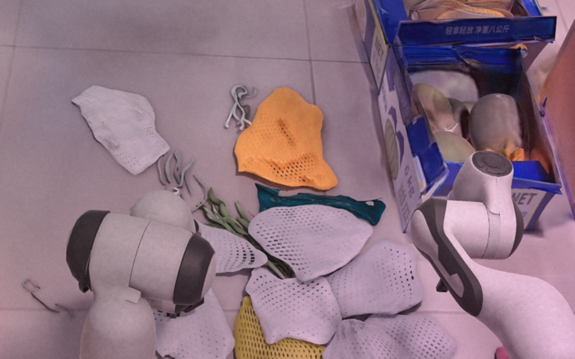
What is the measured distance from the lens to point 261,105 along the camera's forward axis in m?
2.397

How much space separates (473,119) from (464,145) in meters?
0.150

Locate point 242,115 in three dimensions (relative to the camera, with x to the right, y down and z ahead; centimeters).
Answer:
(-11.6, -16.5, 238.1)

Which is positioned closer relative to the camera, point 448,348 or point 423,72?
point 448,348

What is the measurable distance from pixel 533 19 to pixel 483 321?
4.164ft

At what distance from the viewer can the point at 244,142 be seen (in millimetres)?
2309

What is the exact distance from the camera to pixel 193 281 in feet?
4.271

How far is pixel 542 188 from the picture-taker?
84.67 inches

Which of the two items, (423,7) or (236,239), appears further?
(423,7)

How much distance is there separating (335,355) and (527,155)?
0.754 m

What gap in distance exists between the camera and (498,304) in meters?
1.335

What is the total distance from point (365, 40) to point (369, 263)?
2.463ft

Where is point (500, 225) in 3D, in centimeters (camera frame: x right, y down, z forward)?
(34.7, 7.5, 150.7)

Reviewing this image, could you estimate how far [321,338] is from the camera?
198.6 centimetres

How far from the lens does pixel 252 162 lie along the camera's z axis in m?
2.267

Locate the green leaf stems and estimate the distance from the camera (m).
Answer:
[228,226], 2.163 m

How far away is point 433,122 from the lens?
2.325m

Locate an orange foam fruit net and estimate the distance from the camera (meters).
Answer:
(303, 134), 2.344 meters

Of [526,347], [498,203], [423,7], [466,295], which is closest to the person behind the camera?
[526,347]

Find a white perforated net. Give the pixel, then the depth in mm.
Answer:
(282, 320), 2003 mm
